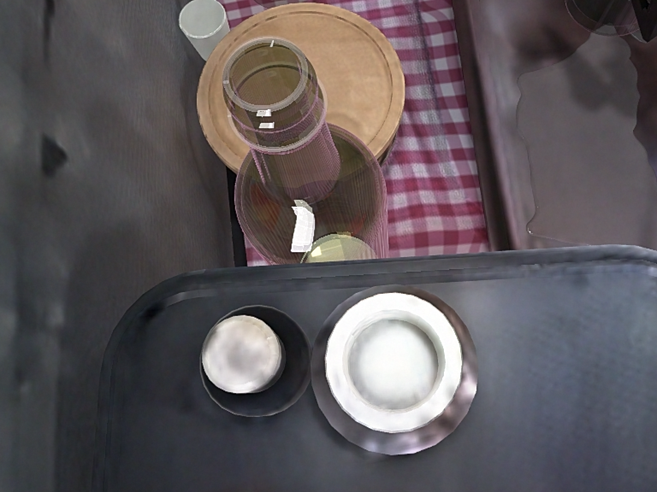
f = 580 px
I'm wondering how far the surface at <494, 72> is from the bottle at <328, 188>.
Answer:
29.0 centimeters
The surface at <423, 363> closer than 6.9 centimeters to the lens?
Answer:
no
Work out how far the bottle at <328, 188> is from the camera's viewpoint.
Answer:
24.0 centimeters
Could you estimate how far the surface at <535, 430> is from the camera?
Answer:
17.0 centimeters
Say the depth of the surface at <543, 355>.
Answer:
17.6 centimeters
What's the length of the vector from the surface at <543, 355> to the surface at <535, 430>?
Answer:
2.2 centimeters
